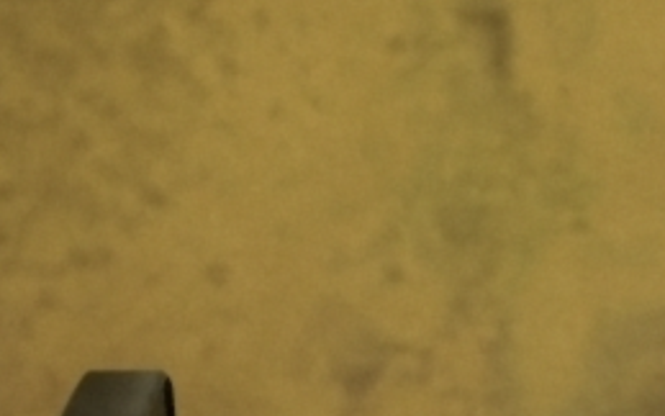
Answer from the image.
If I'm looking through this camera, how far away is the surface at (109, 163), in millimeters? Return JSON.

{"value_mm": 227}

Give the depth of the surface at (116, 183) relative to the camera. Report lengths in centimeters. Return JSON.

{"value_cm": 22.8}

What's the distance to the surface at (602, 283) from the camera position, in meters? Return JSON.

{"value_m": 0.228}

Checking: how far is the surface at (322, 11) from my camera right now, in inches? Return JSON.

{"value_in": 8.6}

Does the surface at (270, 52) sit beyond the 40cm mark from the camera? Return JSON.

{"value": false}

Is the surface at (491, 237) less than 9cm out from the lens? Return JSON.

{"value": false}

